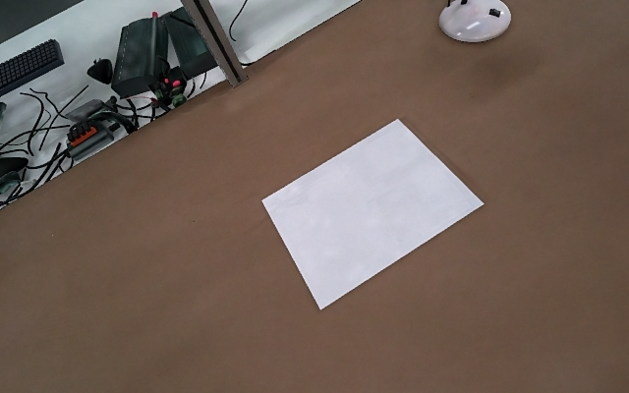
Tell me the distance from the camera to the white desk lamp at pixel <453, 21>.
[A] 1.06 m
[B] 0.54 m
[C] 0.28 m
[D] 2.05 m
B
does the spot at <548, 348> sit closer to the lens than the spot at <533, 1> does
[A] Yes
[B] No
A
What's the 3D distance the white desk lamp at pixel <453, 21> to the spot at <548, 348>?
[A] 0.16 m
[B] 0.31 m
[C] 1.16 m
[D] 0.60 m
D
